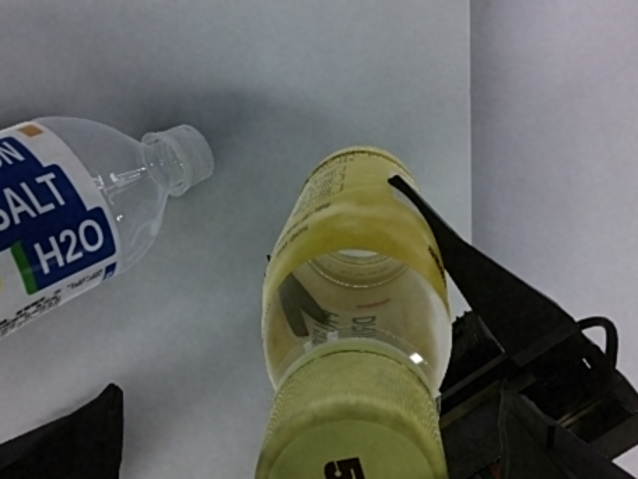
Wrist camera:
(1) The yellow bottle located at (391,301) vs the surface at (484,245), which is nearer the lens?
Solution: yellow bottle located at (391,301)
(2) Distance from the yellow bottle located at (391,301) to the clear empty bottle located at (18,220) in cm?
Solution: 13.1
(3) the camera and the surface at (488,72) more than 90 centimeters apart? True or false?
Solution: False
